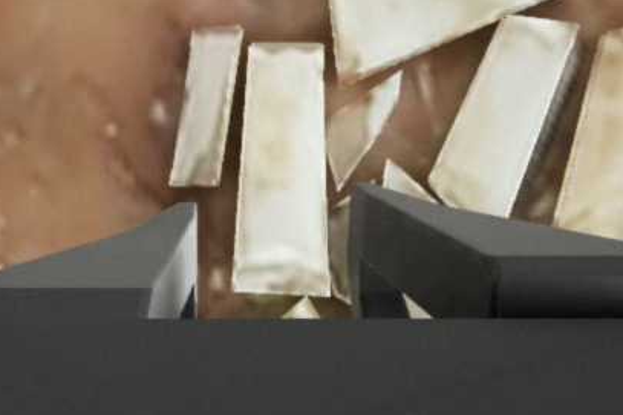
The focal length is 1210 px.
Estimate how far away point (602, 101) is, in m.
0.194
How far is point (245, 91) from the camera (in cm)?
20.2
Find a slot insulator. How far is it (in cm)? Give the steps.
Pixel: (280, 218)
Endpoints: (280, 42), (280, 293)
Apparent size = 293 − 42 = 251 px
Real size ≈ 4.1 cm
Depth = focal length × real size / apparent size = 1210 × 4.1 / 251 = 19.8 cm
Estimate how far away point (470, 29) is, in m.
0.199
